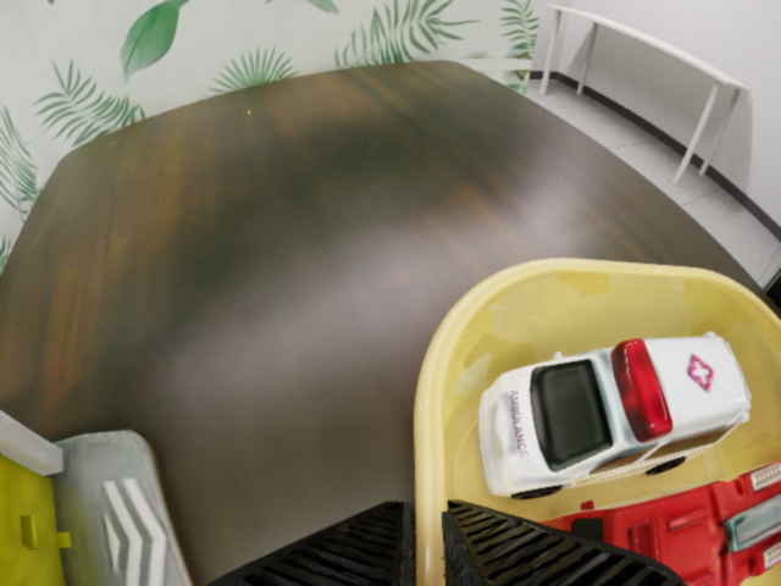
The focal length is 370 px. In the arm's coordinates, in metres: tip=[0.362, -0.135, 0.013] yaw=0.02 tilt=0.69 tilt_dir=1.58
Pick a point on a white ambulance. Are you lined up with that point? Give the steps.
White ambulance: pixel (576, 444)
Spot straight below the gripper: (407, 529)
Gap right in the picture ≈ 0.050 m
Gap up in the picture ≈ 0.018 m
Picture right, in the arm's axes = (cos(yaw), sin(yaw)) = (cos(0.02), sin(0.02)) = (1.000, 0.020)
Picture up, in the arm's axes = (-sin(yaw), cos(yaw)) = (-0.020, 1.000)
Move = gap right · picture right + gap up · picture up = 0.050 · (1.000, 0.020) + 0.018 · (-0.020, 1.000) = (0.050, 0.019) m
Goal = tip + move = (0.362, -0.135) + (0.050, 0.019) = (0.412, -0.116) m
Distance to move = √(0.050² + 0.019²) = 0.053 m
Lined up (within 0.02 m)? 0.053 ≥ 0.02, so no
